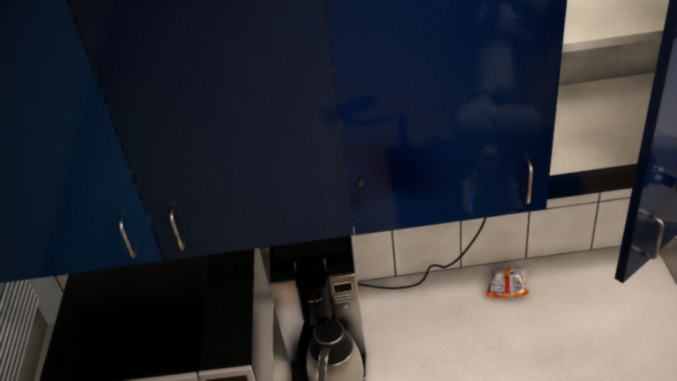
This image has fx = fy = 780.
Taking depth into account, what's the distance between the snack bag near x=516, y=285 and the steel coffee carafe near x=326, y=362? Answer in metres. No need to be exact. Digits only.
0.7

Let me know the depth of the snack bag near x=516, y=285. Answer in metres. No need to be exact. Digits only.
2.3

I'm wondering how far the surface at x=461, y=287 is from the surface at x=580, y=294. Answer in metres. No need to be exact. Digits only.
0.3

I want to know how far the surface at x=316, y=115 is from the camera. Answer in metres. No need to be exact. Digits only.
1.5

